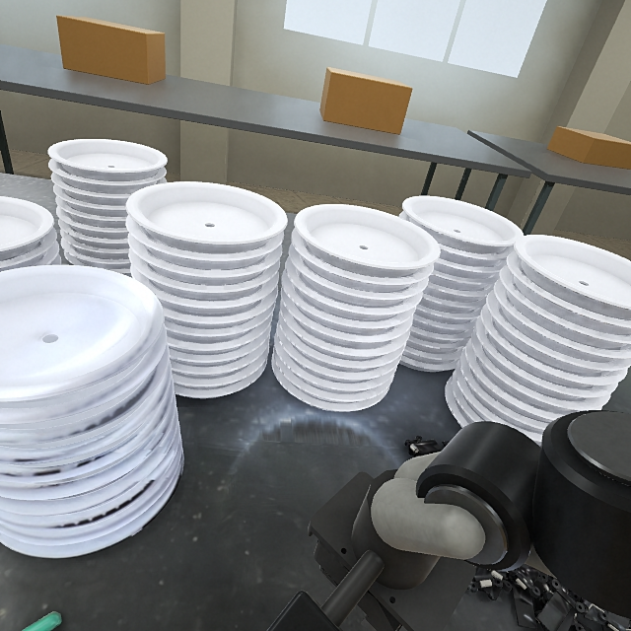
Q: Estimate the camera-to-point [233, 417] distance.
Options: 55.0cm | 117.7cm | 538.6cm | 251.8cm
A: 55.0cm
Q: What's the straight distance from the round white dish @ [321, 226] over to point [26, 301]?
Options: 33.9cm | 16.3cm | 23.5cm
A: 33.9cm
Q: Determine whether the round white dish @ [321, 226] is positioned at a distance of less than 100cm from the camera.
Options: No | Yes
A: Yes
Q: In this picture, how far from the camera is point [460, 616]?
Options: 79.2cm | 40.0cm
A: 40.0cm
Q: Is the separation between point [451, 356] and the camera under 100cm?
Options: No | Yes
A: Yes
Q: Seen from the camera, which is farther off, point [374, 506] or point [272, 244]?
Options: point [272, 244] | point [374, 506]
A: point [272, 244]
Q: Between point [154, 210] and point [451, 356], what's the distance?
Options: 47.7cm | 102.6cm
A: 47.7cm
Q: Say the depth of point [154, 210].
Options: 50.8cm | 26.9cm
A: 50.8cm
